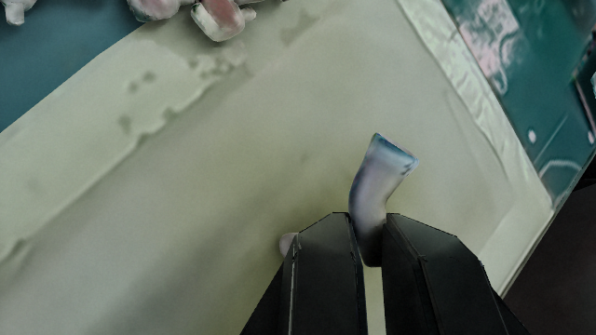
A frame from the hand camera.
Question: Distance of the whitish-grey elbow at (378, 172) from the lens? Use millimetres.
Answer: 98 millimeters

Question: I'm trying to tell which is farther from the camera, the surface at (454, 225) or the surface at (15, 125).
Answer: the surface at (454, 225)

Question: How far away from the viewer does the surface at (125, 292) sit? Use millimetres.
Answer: 133 millimeters

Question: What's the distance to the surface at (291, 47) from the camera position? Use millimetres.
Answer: 159 millimeters

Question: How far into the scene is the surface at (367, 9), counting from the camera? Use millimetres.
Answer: 174 millimeters

